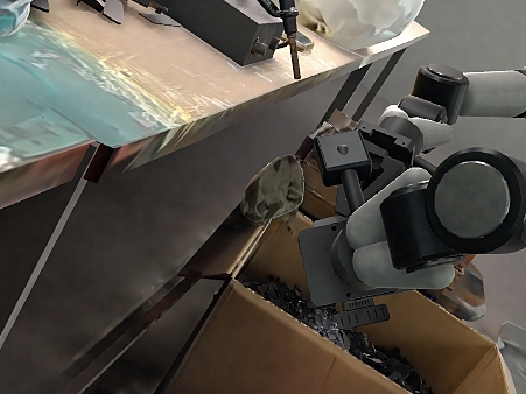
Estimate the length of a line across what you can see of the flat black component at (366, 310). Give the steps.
Physical size ≈ 5.0 cm
Edge pixels: (336, 317), (387, 306)
Size in pixels = √((387 − 336)² + (317 − 306)²) = 52 px
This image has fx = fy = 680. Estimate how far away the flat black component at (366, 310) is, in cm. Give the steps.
Depth = focal length × physical size ÷ size in pixels = 680 × 5.0 ÷ 52 = 65.4 cm
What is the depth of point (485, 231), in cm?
39.4
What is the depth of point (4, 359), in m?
1.21
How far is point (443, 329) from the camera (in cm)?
156.7
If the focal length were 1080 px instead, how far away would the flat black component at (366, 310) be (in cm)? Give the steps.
Depth = focal length × physical size ÷ size in pixels = 1080 × 5.0 ÷ 52 = 103.8 cm
